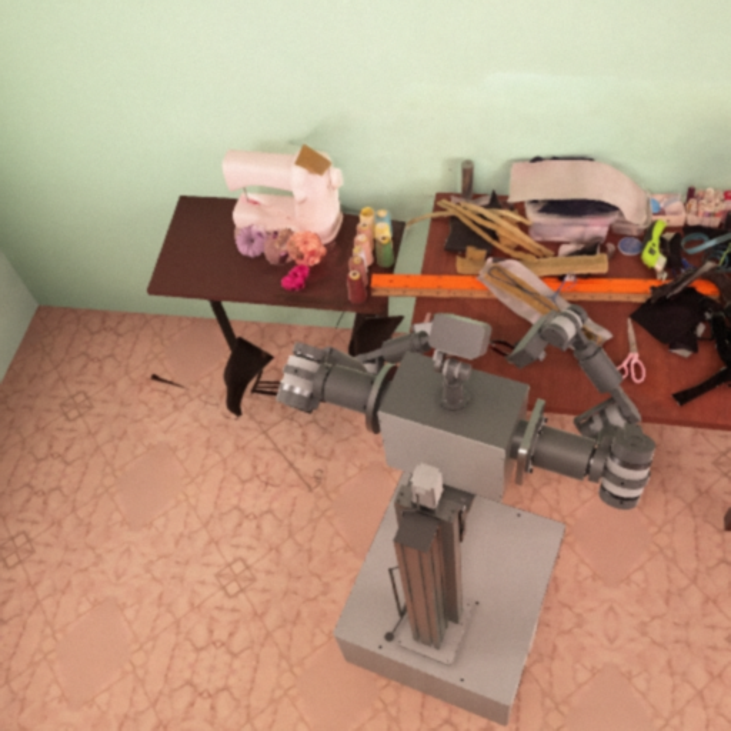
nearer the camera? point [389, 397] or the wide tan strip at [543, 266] point [389, 397]
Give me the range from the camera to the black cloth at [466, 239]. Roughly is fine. roughly 2.6 meters
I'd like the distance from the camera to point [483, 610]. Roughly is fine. roughly 2.4 meters
